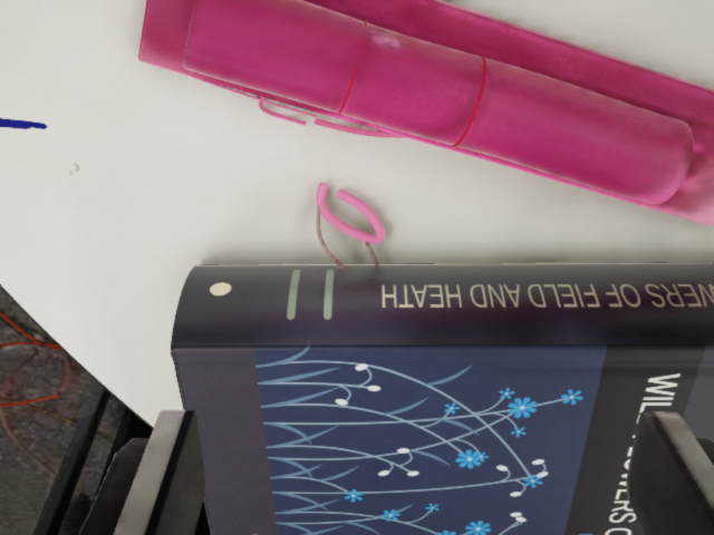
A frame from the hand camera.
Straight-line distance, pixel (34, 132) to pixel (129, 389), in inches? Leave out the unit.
4.7
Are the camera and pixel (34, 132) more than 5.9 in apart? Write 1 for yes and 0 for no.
1
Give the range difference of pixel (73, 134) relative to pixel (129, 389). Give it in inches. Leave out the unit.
-2.7
